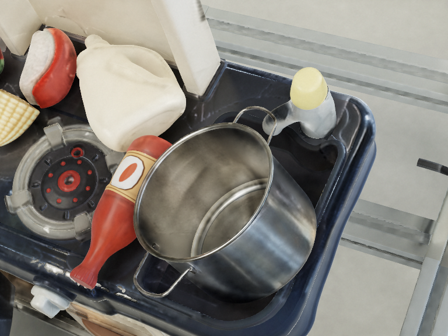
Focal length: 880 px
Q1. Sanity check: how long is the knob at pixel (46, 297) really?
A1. Roughly 2.4 cm.

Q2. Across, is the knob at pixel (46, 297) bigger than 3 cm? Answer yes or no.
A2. no

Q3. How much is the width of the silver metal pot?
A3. 9.9 cm, roughly.

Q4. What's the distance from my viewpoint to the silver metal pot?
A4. The silver metal pot sits about 58.8 cm away.

